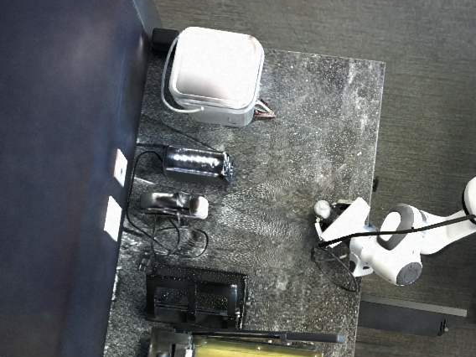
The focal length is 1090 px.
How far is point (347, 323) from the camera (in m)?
2.704
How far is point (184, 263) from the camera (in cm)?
273.0
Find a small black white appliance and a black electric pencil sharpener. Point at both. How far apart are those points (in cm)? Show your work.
Small black white appliance: at (183, 209), depth ≈ 269.9 cm
Black electric pencil sharpener: at (207, 166), depth ≈ 267.8 cm
Difference in the image plane ≈ 12.4 cm
Depth difference = 269.9 − 267.8 = 2.1 cm
Distance = √(difference in the image plane² + depth difference²) = √(12.4² + 2.1²) = 12.6 cm
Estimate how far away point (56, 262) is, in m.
2.132
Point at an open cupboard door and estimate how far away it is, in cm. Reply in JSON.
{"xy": [413, 318], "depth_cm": 298.2}
